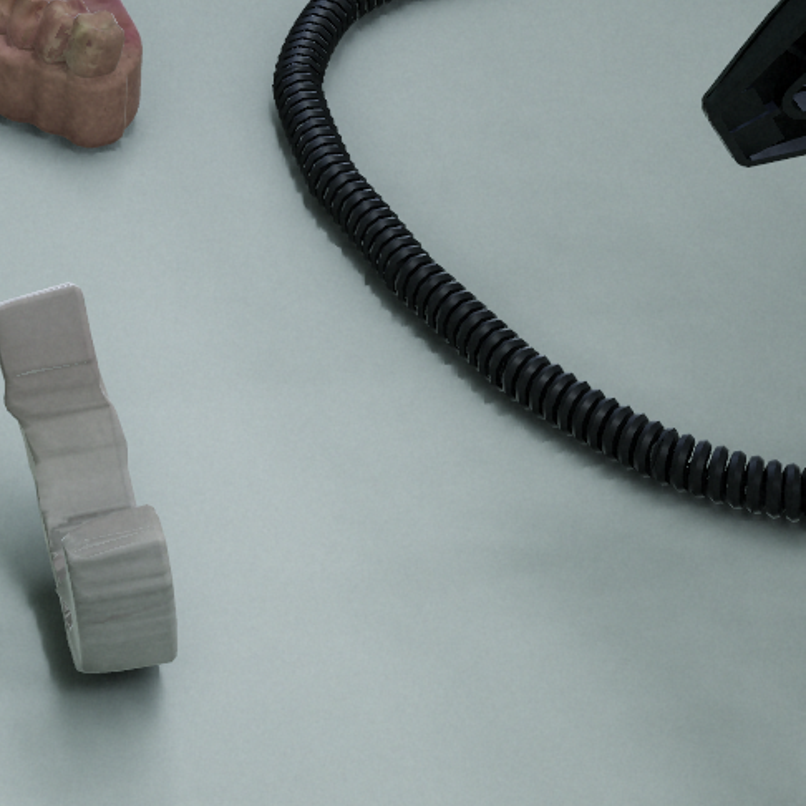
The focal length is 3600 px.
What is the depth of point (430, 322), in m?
0.681
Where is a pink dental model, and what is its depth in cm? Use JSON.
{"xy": [47, 24], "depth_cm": 71.6}
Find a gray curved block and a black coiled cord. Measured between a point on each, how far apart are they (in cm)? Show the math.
Gray curved block: at (75, 476), depth ≈ 60.9 cm
Black coiled cord: at (521, 378), depth ≈ 66.2 cm
Difference across the image ≈ 8.1 cm
Depth difference = 66.2 - 60.9 = 5.3 cm
Distance = √(difference across the image² + depth difference²) = √(8.1² + 5.3²) = 9.7 cm
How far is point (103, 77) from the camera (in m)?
0.718
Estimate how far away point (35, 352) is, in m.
0.603
